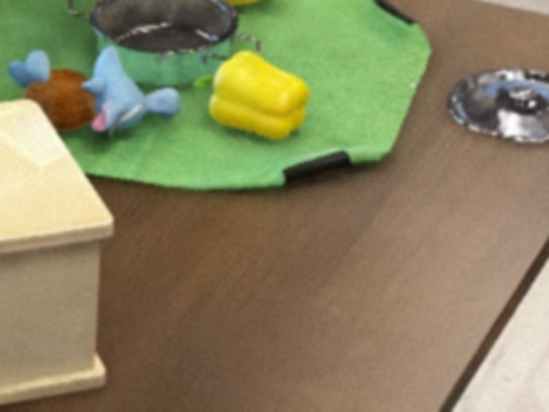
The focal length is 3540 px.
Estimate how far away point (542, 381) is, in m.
3.336
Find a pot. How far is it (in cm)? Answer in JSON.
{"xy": [174, 24], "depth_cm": 240.9}
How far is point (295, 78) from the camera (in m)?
2.277
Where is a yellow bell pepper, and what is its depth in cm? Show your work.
Position in the image: (249, 94)
Edges: (211, 73), (302, 124)
Apparent size = √((302 − 211)² + (124 − 73)²) = 104 px
Physical size ≈ 6.9 cm
Distance = focal length × physical size ÷ apparent size = 3540 × 6.9 ÷ 104 = 234.9 cm
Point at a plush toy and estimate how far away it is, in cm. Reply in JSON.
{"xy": [116, 96], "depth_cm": 225.8}
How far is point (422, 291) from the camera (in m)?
2.128
